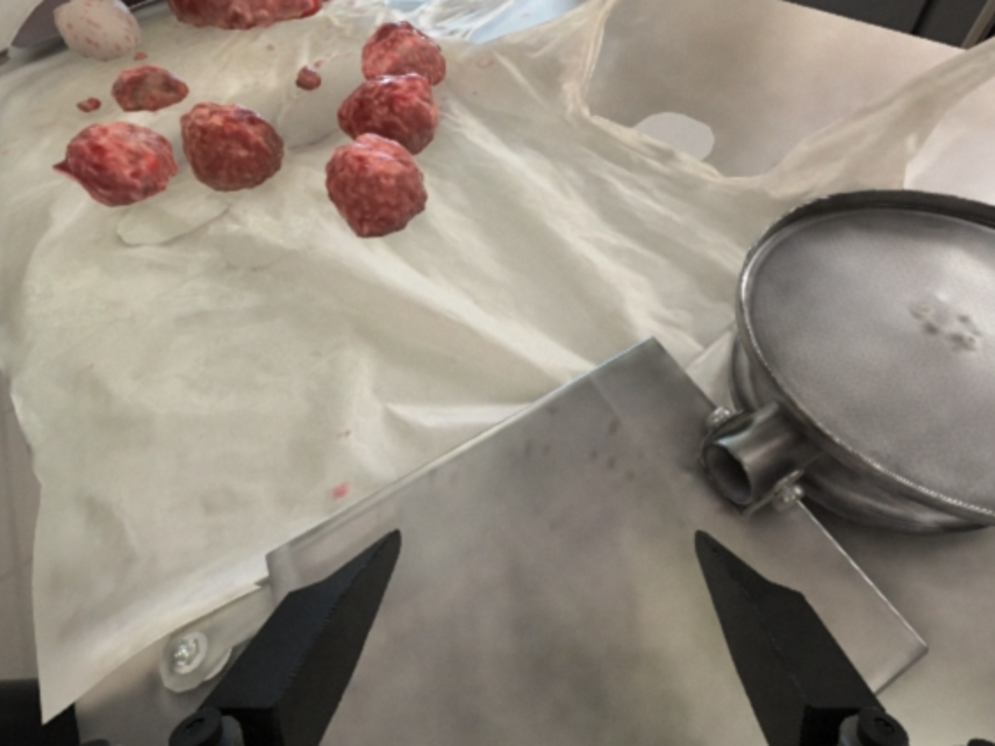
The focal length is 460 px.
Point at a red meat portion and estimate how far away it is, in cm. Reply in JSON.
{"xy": [365, 171], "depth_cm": 30.9}
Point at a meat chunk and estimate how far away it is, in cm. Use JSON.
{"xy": [162, 85], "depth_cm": 47.4}
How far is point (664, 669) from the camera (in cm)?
15.9
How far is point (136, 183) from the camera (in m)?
0.386
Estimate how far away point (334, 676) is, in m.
0.094
